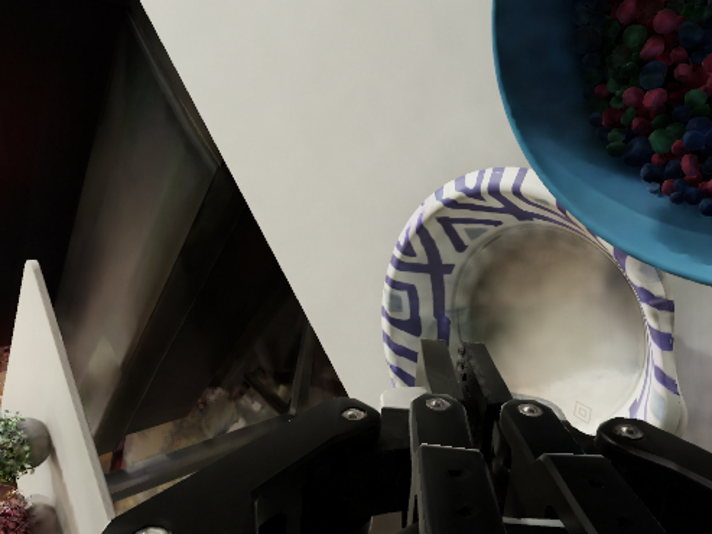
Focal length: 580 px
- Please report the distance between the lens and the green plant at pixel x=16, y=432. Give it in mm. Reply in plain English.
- In camera coordinates, the green plant at pixel x=16, y=432 has a depth of 1069 mm.
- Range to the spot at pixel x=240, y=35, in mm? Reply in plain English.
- The distance from the camera to the spot at pixel x=240, y=35 is 446 mm.
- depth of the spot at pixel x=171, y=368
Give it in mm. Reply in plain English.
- The range from the camera to the spot at pixel x=171, y=368 is 1763 mm.
